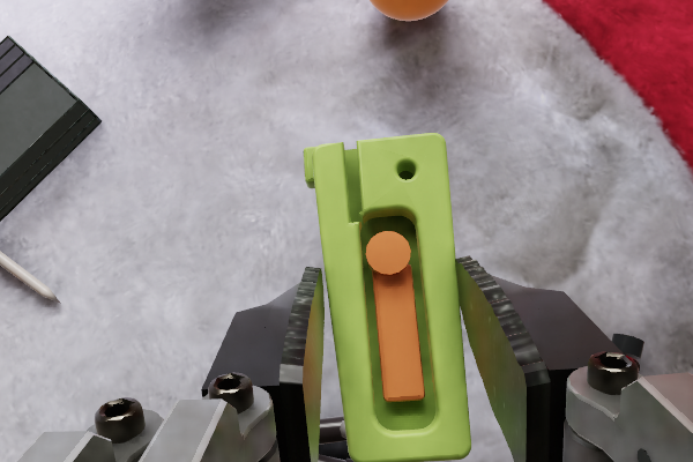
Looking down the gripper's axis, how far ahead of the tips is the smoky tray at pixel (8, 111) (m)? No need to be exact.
0.12 m from the fingertips.

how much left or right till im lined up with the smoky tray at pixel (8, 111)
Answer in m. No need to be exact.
0.15 m to the left.

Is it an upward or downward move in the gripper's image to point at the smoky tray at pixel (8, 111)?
The answer is up.

